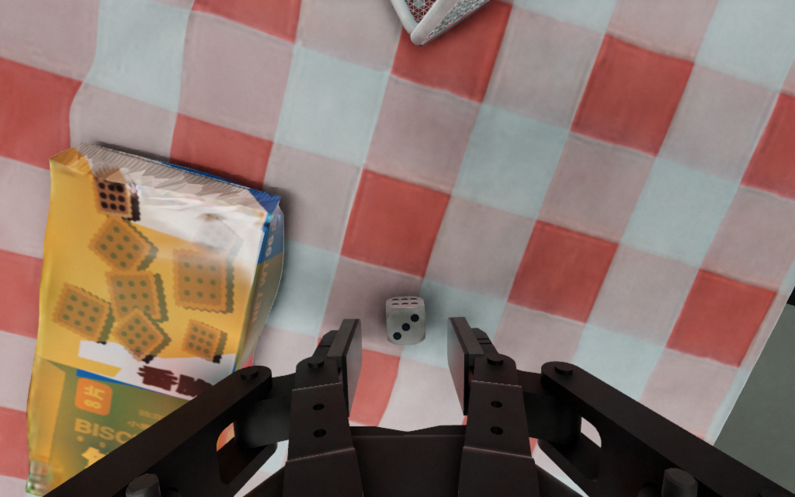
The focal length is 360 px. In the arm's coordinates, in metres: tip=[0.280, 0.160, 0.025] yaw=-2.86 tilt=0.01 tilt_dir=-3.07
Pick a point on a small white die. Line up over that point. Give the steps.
Small white die: pixel (407, 321)
Going straight down, the gripper lands at: (404, 339)
Gap right in the image ≈ 0.002 m
Gap up in the image ≈ 0.009 m
Image right, in the arm's axes = (cos(yaw), sin(yaw)) = (cos(-2.86), sin(-2.86)) = (-0.961, -0.278)
Image up, in the arm's axes = (-sin(yaw), cos(yaw)) = (0.278, -0.961)
Move = gap right × image right + gap up × image up = 0.002 × (-0.961, -0.278) + 0.009 × (0.278, -0.961) = (0.001, -0.009) m
New position = tip + move = (0.280, 0.160) + (0.001, -0.009) = (0.281, 0.151) m
Distance to move = √(0.001² + (-0.009)²) = 0.009 m
Lined up already (within 0.02 m)? 0.009 < 0.02, so yes
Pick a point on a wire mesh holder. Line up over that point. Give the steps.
Wire mesh holder: pixel (419, 34)
Going straight down, the gripper lands at: (404, 339)
Gap right in the image ≈ 0.009 m
Gap up in the image ≈ 0.123 m
Image right, in the arm's axes = (cos(yaw), sin(yaw)) = (cos(-2.86), sin(-2.86)) = (-0.961, -0.278)
Image up, in the arm's axes = (-sin(yaw), cos(yaw)) = (0.278, -0.961)
Move = gap right × image right + gap up × image up = 0.009 × (-0.961, -0.278) + 0.123 × (0.278, -0.961) = (0.026, -0.121) m
New position = tip + move = (0.280, 0.160) + (0.026, -0.121) = (0.306, 0.039) m
Distance to move = √(0.026² + (-0.121)²) = 0.124 m
Lined up already (within 0.02 m)? 0.124 ≥ 0.02, so no
